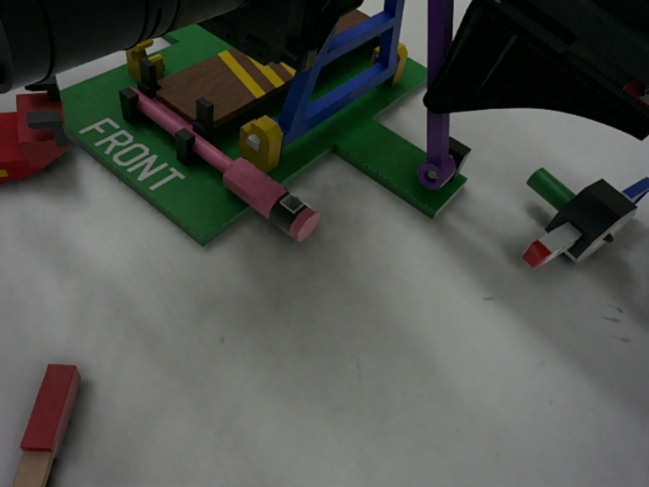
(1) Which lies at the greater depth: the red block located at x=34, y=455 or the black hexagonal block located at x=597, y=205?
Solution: the black hexagonal block
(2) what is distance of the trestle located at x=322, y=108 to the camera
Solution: 13.5 in
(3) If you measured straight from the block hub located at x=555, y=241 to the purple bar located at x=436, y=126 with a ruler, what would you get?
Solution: 4.0 in
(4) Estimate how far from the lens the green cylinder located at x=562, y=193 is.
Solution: 13.3 in
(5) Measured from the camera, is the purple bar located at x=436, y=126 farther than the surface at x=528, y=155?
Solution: no
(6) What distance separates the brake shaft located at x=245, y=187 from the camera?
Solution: 11.7 in
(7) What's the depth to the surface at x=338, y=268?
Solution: 12.0 in
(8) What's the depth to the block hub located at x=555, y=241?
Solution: 12.2 in
